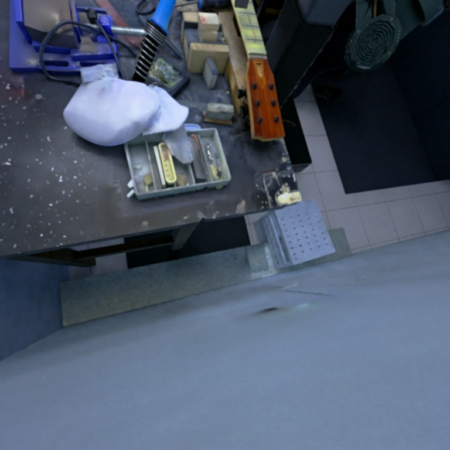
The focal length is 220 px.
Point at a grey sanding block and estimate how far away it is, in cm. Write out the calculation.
Pixel: (214, 113)
Edges: (205, 110), (233, 113)
Apparent size = sqrt((233 - 205)^2 + (113 - 110)^2) = 28 px
Actual size: about 6.0 cm
Depth = focal length * actual size / apparent size = 220 * 6.0 / 28 = 47.1 cm
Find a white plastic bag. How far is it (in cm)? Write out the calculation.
Pixel: (139, 104)
Edges: (65, 122), (171, 96)
Apparent size = sqrt((171 - 65)^2 + (122 - 96)^2) = 109 px
Actual size: about 18.5 cm
Depth = focal length * actual size / apparent size = 220 * 18.5 / 109 = 37.3 cm
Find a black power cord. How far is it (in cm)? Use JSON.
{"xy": [94, 16], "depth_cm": 41.6}
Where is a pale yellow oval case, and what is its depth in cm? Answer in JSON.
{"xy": [166, 156], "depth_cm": 41.7}
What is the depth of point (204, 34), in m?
0.454
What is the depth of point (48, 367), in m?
0.424
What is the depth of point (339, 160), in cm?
167.5
